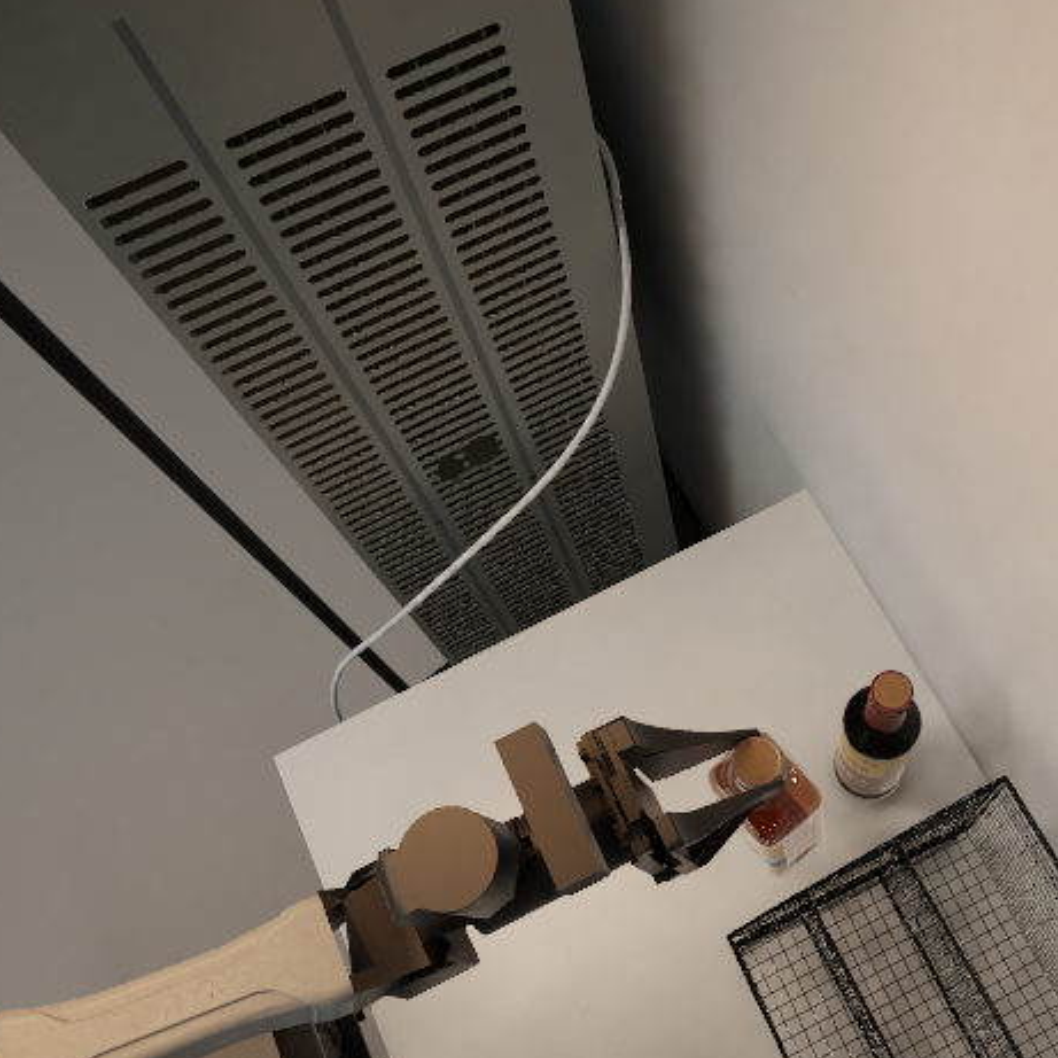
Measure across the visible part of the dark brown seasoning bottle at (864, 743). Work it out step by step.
Actual span ≈ 5.8 cm
Opposite edges: (840, 736), (908, 756)
Span in pixels = √((908 - 840)² + (756 - 736)²) = 71 px
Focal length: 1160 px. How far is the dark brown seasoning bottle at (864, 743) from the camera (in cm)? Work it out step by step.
Distance from the camera = focal length · actual span / span in pixels = 1160 · 5.8 / 71 = 94.8 cm
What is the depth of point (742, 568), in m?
1.148
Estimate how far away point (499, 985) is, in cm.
103.0
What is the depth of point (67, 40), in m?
0.622
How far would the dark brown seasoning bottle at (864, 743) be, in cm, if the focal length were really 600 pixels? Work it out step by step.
Distance from the camera = focal length · actual span / span in pixels = 600 · 5.8 / 71 = 49.0 cm
